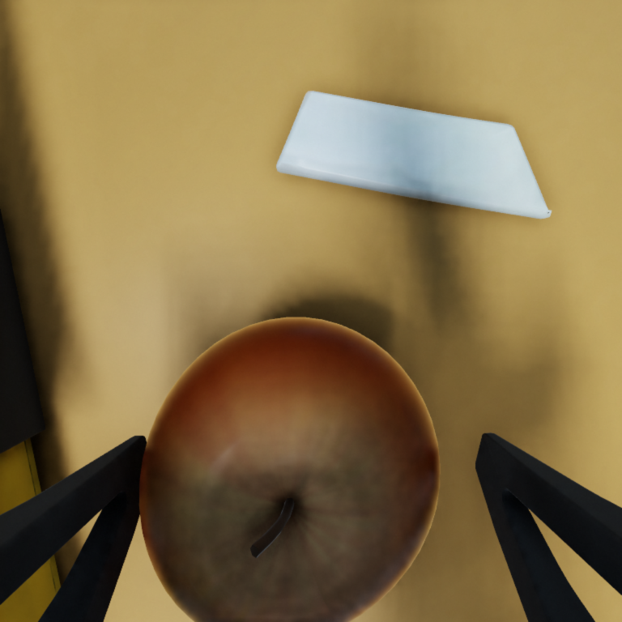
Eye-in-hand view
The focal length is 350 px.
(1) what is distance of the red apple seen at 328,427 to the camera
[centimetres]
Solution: 7.3
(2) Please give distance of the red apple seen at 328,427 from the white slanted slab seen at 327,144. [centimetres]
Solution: 9.9
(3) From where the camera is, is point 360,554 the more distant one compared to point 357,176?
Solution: Nope
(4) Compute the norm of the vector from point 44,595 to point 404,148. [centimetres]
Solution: 21.6
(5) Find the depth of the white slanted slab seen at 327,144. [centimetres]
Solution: 12.6
